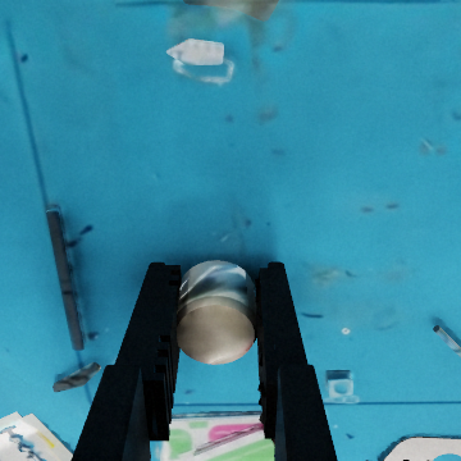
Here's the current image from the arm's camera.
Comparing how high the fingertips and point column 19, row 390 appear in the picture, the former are higher.
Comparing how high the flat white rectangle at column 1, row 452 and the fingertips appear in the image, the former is lower.
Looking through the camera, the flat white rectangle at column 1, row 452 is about 17.7 centimetres away.
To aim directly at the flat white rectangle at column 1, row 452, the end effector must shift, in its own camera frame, down.
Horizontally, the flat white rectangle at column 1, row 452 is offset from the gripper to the left.
